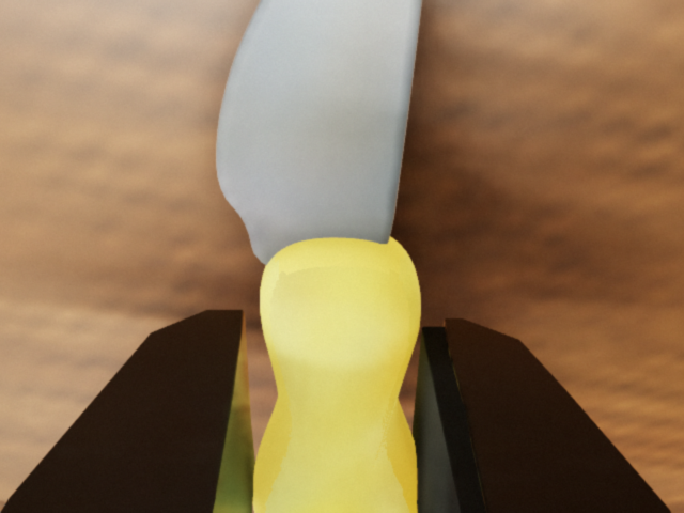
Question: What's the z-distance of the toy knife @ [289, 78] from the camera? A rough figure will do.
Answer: approximately 2 in

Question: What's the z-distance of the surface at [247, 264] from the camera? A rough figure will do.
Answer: approximately 4 in

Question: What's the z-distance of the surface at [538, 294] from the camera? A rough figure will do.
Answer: approximately 4 in

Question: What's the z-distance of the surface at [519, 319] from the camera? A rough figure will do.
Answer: approximately 4 in

